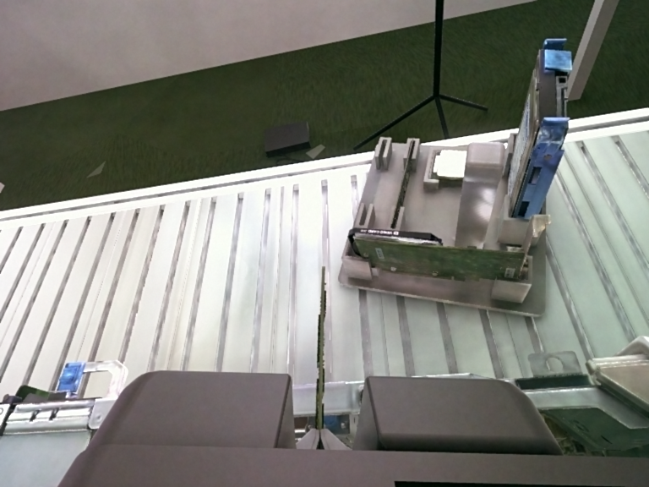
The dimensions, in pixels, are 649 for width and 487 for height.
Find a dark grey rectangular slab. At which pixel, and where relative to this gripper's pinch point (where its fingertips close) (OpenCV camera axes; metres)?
(285, 135), offset (-0.177, -0.566, 1.663)

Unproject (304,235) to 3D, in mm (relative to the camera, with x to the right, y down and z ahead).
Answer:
(-25, -10, 497)

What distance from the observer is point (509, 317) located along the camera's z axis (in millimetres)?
392

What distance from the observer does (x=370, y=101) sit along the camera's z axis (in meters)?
1.884

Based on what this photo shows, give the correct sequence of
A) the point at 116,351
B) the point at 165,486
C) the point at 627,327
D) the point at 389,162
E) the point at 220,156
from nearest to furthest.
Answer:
the point at 165,486 < the point at 627,327 < the point at 116,351 < the point at 389,162 < the point at 220,156

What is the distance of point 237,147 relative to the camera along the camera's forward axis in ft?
6.225

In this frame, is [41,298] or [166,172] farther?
[166,172]

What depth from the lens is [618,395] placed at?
0.204m

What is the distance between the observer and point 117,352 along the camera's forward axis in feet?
1.507

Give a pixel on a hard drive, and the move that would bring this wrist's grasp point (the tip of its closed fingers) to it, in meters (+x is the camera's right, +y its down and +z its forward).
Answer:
[546,154], offset (0.186, -0.147, 0.179)

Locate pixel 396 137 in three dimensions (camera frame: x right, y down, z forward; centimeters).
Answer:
(31.4, -46.0, 172.2)

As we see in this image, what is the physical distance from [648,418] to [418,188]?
338 mm

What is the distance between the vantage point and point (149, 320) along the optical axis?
18.67 inches

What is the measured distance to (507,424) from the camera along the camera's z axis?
43 mm

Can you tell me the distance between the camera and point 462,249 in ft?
1.130

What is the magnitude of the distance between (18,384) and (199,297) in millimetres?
226

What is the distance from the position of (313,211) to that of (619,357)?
36.5 cm

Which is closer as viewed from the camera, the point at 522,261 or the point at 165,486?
the point at 165,486

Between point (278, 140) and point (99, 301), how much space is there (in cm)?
140.8
